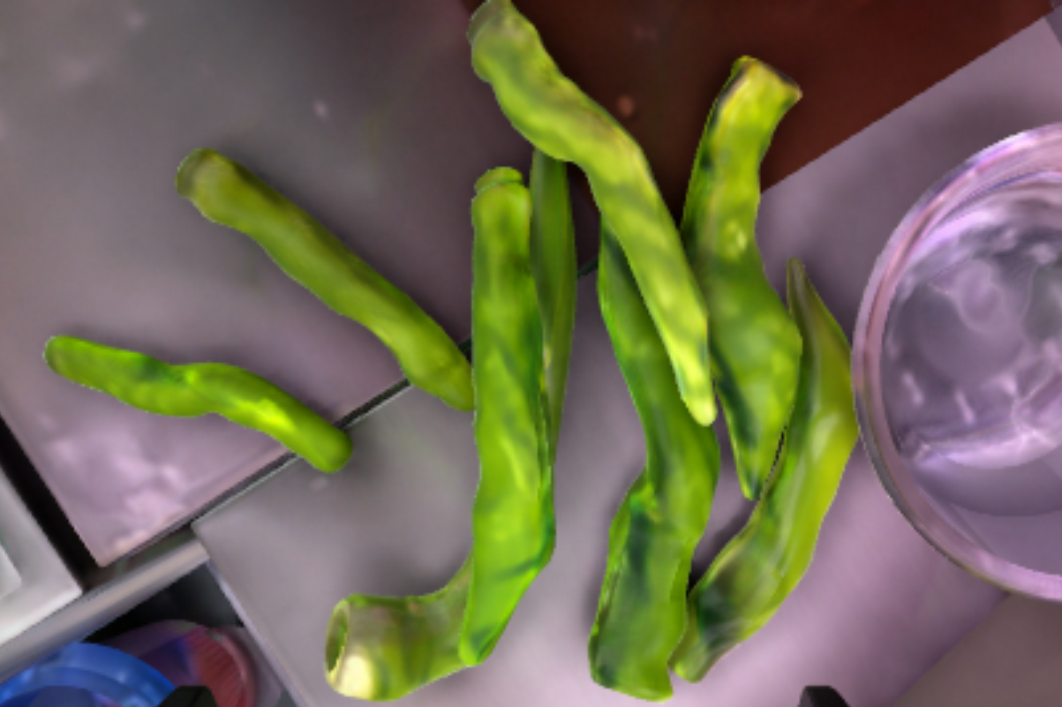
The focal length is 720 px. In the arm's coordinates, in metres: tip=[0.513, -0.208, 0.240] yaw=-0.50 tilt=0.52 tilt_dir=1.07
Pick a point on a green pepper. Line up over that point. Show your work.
Green pepper: pixel (504, 533)
Spot straight below the gripper: (549, 481)
Error right in the image ≈ -0.019 m
Error up in the image ≈ -0.020 m
Image right, in the arm's axes = (cos(yaw), sin(yaw)) = (cos(-0.50), sin(-0.50)) = (0.878, -0.479)
Image up, in the arm's axes = (-sin(yaw), cos(yaw)) = (0.479, 0.878)
Move = error right × image right + error up × image up = -0.019 × (0.878, -0.479) + (-0.020) × (0.479, 0.878) = (-0.026, -0.008) m
New position = tip + move = (0.513, -0.208) + (-0.026, -0.008) = (0.487, -0.216) m
Length of the move = √((-0.026)² + (-0.008)²) = 0.027 m
Lined up already (within 0.02 m)? 0.027 ≥ 0.02, so no
